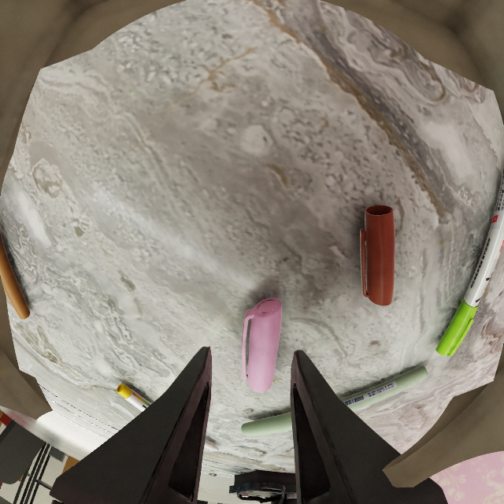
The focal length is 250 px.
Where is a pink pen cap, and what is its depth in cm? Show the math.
Location: (259, 365)
Edges: (241, 342), (277, 345)
Size in pixels = sqrt((277 - 241)**2 + (345 - 342)**2) = 36 px
Actual size ~ 1.6 cm
Distance = focal length * actual size / size in pixels = 250 * 1.6 / 36 = 11.1 cm
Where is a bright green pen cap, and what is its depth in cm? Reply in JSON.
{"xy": [457, 331], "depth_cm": 10.3}
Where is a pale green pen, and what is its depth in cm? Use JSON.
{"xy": [364, 399], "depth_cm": 13.2}
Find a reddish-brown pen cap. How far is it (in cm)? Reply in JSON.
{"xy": [379, 294], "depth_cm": 8.9}
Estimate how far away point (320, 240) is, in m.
0.09
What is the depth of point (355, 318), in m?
0.11
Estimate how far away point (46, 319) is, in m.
0.12
